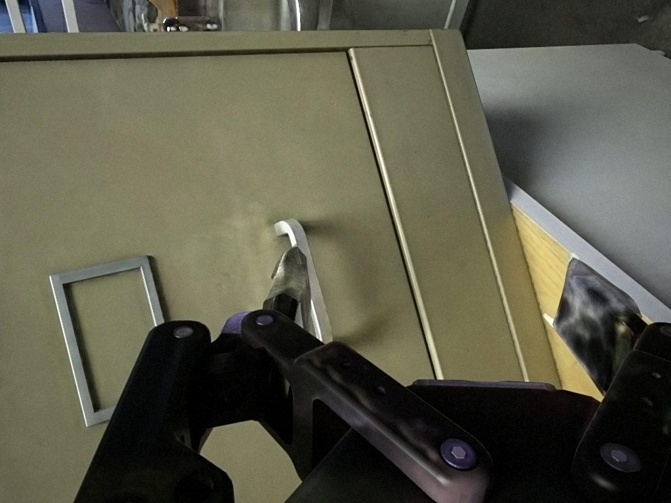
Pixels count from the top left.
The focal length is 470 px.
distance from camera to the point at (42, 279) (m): 0.267
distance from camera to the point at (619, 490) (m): 0.069
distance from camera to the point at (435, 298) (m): 0.377
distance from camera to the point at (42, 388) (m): 0.260
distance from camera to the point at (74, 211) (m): 0.279
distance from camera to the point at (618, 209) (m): 0.492
